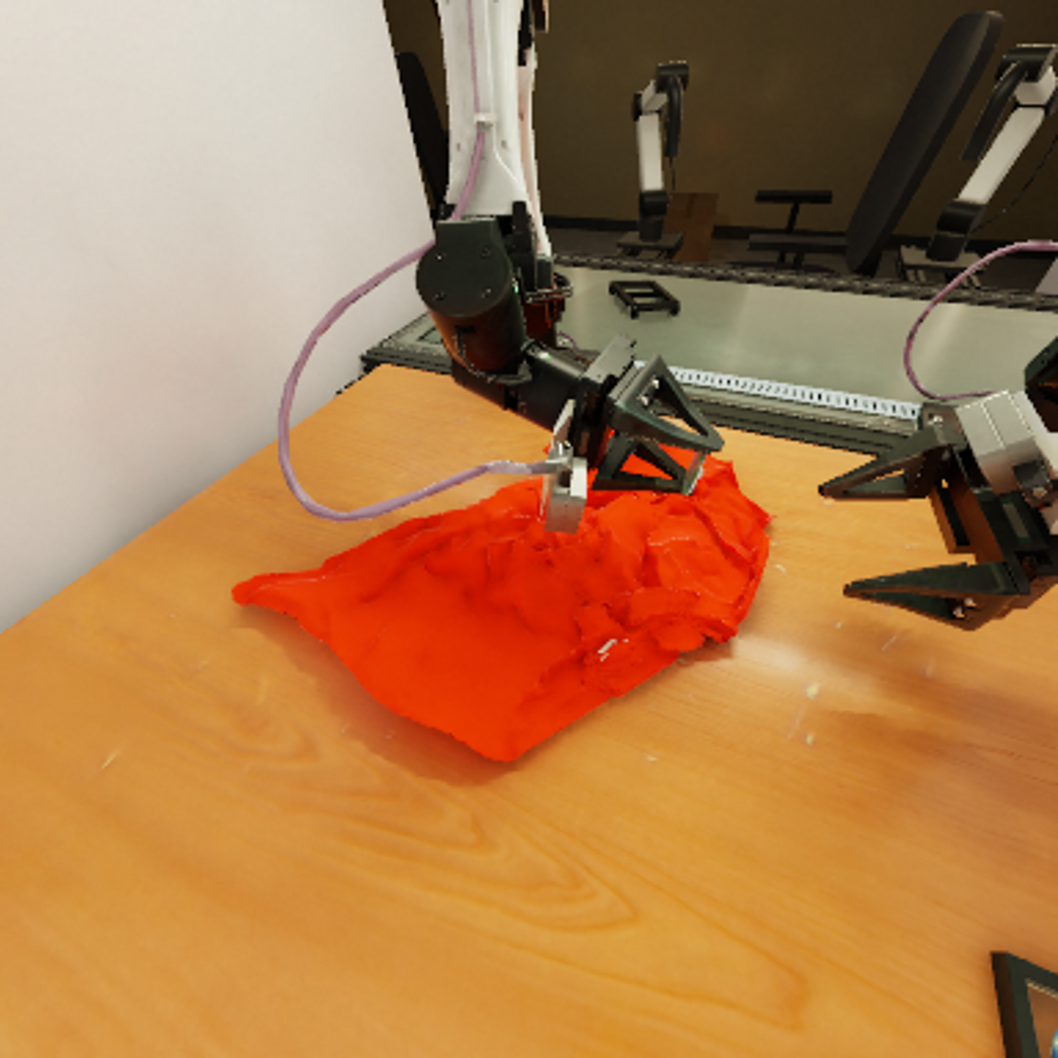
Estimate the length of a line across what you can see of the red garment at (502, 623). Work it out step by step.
Real span ≈ 36.9 cm
Opposite edges: (358, 677), (765, 528)
Apparent span = √((765 − 358)² + (677 − 528)²) = 433 px
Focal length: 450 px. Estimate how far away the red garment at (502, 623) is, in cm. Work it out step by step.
Depth = focal length × real span / apparent span = 450 × 36.9 / 433 = 38.3 cm
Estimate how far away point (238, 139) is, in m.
0.537
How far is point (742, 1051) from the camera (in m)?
0.226
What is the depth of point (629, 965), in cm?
24.9
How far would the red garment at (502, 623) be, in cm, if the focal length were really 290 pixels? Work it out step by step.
Depth = focal length × real span / apparent span = 290 × 36.9 / 433 = 24.7 cm
